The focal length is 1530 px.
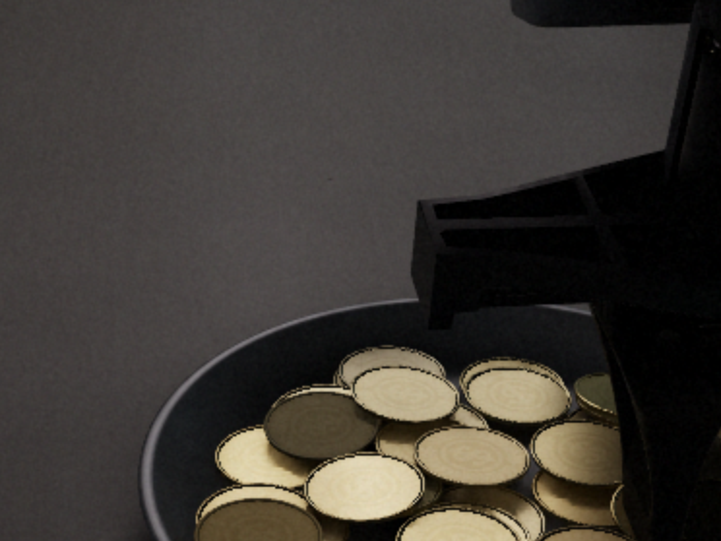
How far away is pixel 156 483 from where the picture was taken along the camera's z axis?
0.41 metres

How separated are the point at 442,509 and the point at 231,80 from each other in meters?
0.37

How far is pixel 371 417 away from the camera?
0.46 meters

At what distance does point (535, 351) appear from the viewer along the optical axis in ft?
1.66

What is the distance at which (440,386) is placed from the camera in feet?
1.55

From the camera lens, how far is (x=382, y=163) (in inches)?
25.91

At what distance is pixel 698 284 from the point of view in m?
0.30

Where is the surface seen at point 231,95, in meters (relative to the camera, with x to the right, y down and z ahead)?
(-0.061, -0.082, 0.723)

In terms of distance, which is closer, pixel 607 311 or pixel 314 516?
pixel 607 311

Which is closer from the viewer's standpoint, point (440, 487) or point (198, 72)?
point (440, 487)

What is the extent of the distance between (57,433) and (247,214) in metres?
0.17

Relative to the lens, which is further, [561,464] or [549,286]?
[561,464]

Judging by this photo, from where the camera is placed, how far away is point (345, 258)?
0.57 m

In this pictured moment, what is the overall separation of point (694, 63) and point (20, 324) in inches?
11.15

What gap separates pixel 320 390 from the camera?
471 millimetres

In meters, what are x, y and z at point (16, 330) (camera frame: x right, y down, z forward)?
(-0.115, 0.020, 0.513)

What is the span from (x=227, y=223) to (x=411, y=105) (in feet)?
0.53
